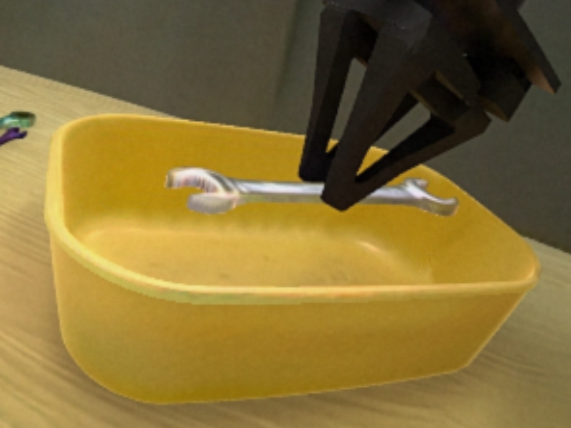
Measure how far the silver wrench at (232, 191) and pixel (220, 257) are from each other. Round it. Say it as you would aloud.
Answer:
Four inches
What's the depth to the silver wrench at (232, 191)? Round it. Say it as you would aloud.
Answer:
Eight inches
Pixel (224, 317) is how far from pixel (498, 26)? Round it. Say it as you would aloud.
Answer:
Six inches
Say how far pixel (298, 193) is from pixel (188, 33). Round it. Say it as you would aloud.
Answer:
Thirteen inches
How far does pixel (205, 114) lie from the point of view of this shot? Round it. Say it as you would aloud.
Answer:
Twenty-one inches
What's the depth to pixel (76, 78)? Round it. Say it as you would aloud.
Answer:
Twenty-one inches
